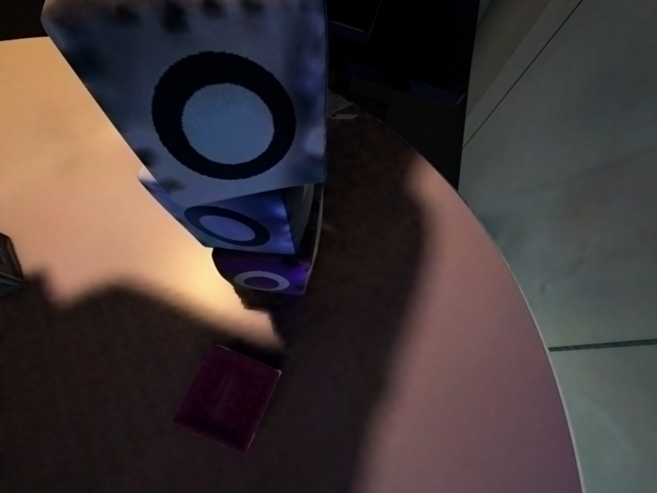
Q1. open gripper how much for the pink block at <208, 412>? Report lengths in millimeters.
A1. It's about 54 mm across.

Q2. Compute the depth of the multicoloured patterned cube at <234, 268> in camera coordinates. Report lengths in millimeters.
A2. 236 mm or so.

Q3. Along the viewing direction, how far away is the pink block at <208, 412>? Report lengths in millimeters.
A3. I'd estimate 206 mm.

